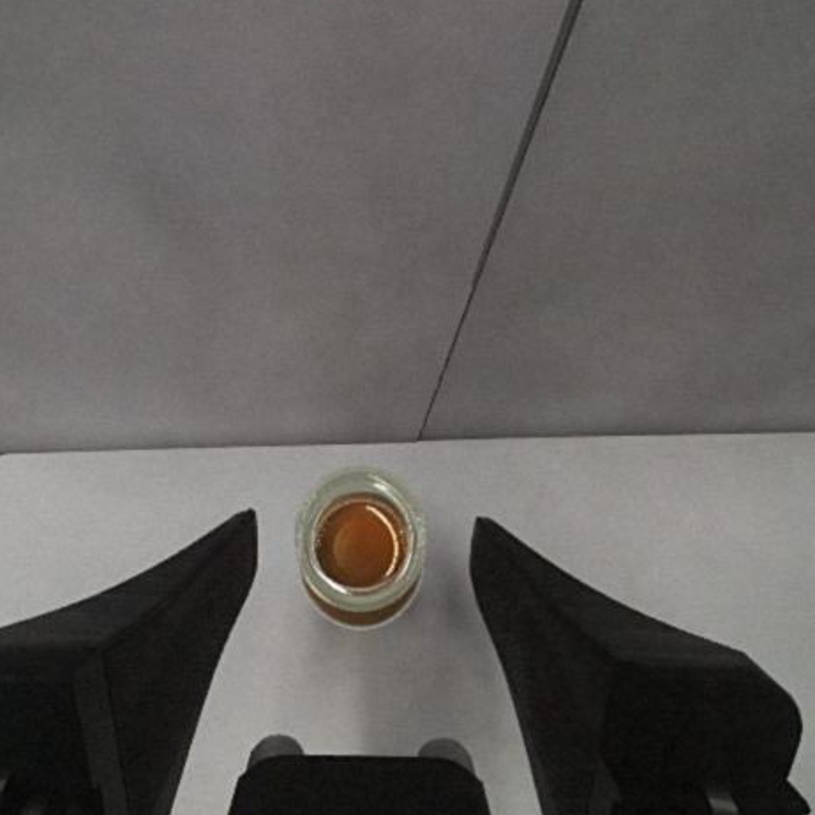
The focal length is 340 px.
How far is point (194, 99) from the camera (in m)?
0.10
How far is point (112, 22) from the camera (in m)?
0.09
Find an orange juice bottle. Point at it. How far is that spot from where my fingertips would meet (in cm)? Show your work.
Where the fingertips would meet: pixel (364, 538), depth ≈ 11.8 cm
Orange juice bottle: pixel (387, 540), depth ≈ 12.9 cm
Ahead = object depth - fingertip depth = 12.9 - 11.8 = 1.1 cm
Right of the fingertips ≈ 0.9 cm
Down from the fingertips ≈ 0.6 cm
Distance = √(ahead² + right² + down²) = √(1.1² + 0.9² + 0.6²) = 1.5 cm
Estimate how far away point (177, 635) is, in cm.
6.8
